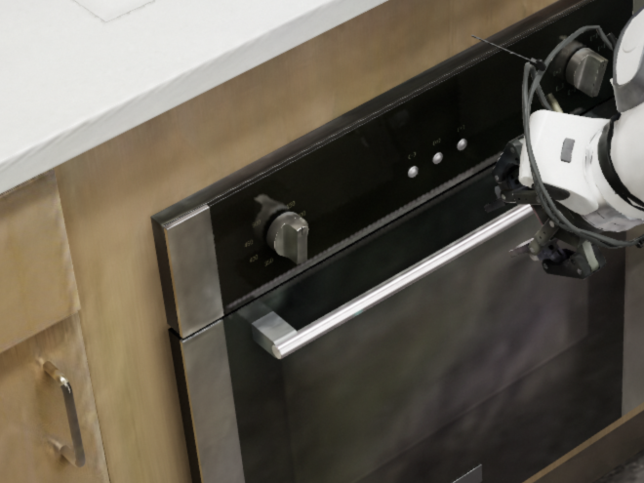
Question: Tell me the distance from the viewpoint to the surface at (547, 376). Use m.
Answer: Depth: 2.25 m.

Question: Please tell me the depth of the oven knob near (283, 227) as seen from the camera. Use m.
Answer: That's 1.84 m.

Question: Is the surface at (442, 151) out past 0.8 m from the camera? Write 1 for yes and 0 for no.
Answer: 1

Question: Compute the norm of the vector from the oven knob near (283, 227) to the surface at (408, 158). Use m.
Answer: Around 0.16 m, point to point.

